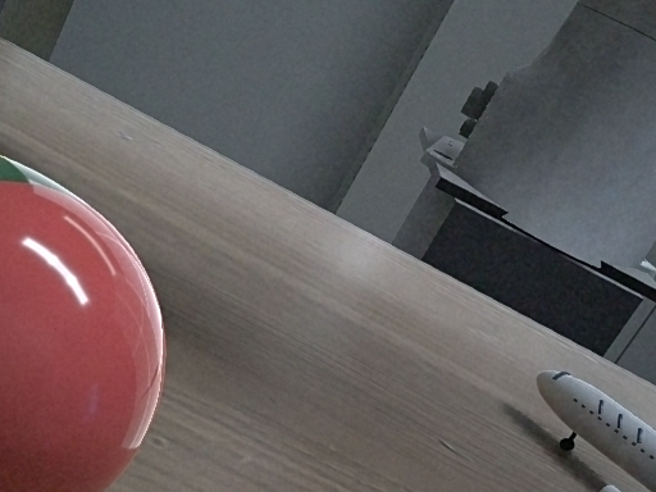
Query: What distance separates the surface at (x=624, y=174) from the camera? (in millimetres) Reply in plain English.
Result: The camera is separated from the surface at (x=624, y=174) by 677 millimeters.
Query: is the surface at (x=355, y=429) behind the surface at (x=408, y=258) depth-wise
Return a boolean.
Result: false
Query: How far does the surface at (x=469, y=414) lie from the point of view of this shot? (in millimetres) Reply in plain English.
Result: Measured from the camera, the surface at (x=469, y=414) is 320 millimeters away.
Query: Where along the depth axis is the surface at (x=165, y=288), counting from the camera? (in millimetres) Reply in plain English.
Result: Measured from the camera, the surface at (x=165, y=288) is 287 millimeters away.
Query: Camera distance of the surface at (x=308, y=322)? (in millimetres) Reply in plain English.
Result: The z-distance from the camera to the surface at (x=308, y=322) is 321 millimeters.
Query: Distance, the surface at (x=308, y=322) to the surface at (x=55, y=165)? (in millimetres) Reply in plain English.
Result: The direct distance between the surface at (x=308, y=322) and the surface at (x=55, y=165) works out to 101 millimeters.
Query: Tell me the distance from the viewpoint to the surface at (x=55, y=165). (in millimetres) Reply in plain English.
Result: Seen from the camera, the surface at (x=55, y=165) lies at a depth of 335 millimeters.
